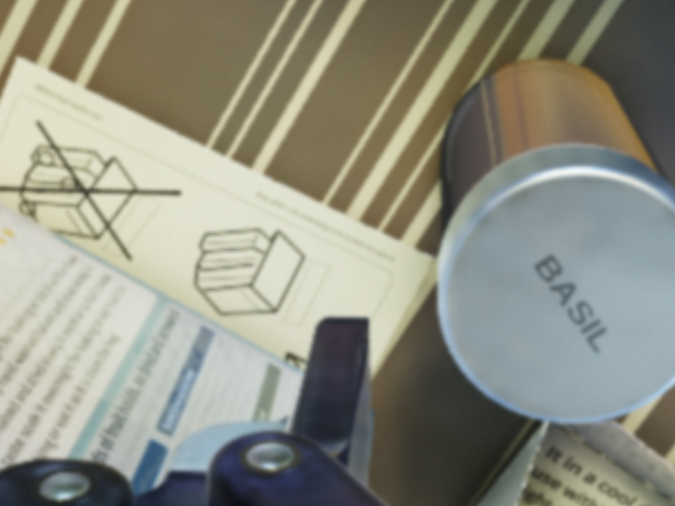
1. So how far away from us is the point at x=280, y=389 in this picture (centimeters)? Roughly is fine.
~29 cm
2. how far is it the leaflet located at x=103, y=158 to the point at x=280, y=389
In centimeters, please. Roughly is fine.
~7 cm
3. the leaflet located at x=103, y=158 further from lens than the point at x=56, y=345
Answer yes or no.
yes
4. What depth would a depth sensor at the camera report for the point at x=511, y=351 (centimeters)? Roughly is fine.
~20 cm
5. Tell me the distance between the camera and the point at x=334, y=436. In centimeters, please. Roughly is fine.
~13 cm
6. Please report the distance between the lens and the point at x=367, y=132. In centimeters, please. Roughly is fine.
~29 cm
